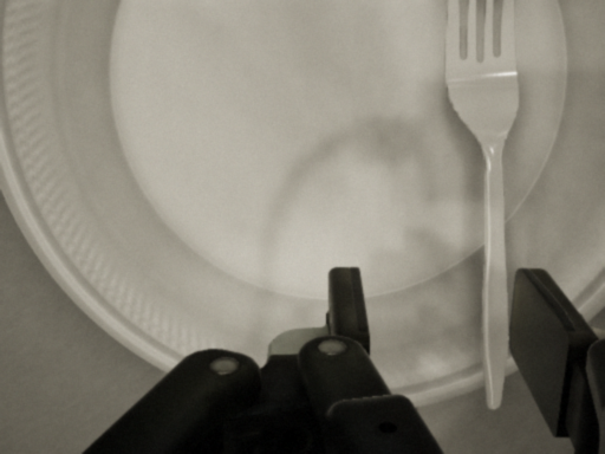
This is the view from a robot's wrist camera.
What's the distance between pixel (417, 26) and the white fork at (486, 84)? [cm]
That's roughly 3.0 centimeters.

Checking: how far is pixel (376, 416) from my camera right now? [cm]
I'd say 10.0 centimeters.

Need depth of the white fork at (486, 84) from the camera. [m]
The depth is 0.241 meters.

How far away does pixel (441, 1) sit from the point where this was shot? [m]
Approximately 0.236 meters.

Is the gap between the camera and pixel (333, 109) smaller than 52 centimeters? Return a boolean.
true

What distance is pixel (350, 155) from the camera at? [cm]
Its depth is about 25.3 centimeters.

